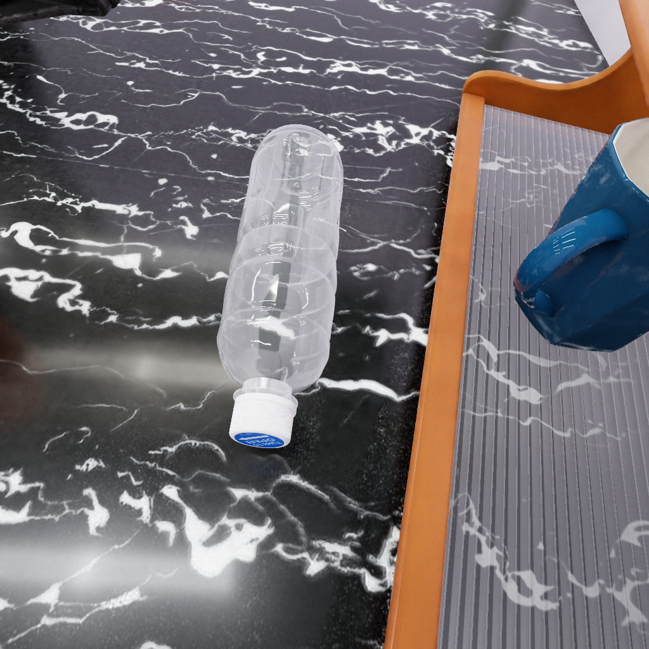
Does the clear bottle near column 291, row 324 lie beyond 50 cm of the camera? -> No
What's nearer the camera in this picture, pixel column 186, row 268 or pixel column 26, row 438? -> Pixel column 26, row 438
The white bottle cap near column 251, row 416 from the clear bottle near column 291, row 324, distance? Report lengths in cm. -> 4.8 cm
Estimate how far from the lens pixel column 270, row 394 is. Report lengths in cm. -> 20.9 cm
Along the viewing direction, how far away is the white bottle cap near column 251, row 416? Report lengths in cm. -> 20.4 cm
